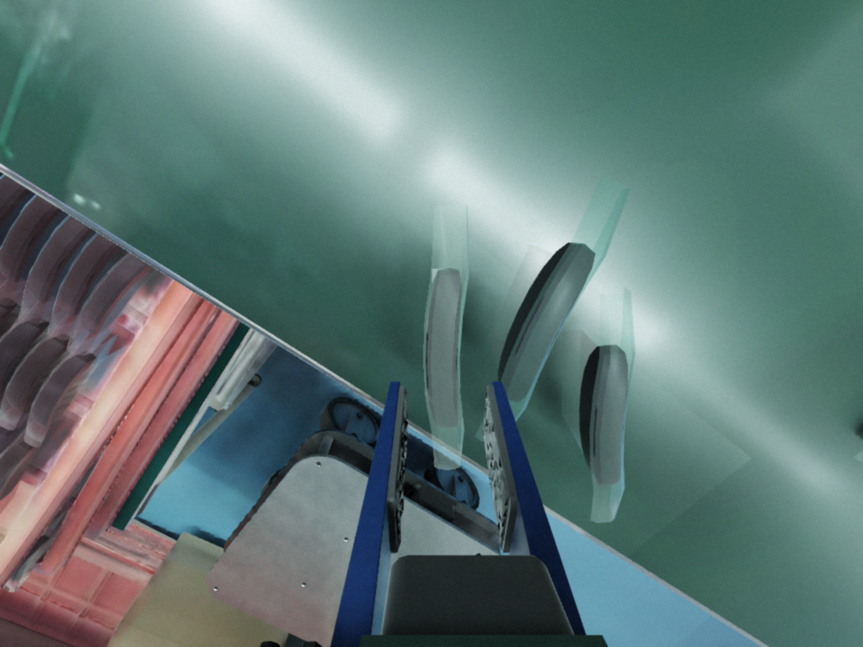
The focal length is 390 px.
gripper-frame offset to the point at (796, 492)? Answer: Right by 27.4 cm, down by 15.3 cm and forward by 7.9 cm
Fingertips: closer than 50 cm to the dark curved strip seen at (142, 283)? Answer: Yes
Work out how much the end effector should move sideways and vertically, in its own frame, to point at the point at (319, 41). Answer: Left by 6.2 cm and up by 13.4 cm
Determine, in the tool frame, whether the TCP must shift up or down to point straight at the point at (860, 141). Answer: Up
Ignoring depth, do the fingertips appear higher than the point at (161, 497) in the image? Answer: Yes
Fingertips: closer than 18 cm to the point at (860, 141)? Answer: No
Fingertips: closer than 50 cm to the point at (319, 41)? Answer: Yes
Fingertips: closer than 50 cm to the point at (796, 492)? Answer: Yes
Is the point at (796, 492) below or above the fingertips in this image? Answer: Below
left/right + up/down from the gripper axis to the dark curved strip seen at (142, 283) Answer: Left by 23.1 cm and down by 1.5 cm
